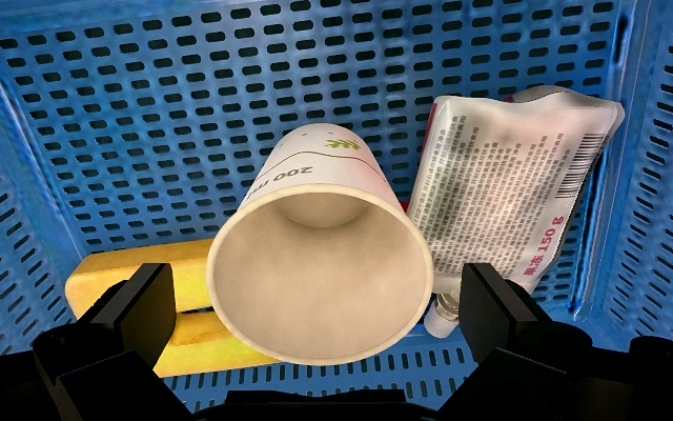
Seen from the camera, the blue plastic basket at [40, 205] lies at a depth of 23 cm.
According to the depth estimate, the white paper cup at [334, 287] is 20 cm from the camera.
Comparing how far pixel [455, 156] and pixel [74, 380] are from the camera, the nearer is pixel [74, 380].
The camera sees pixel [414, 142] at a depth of 22 cm.
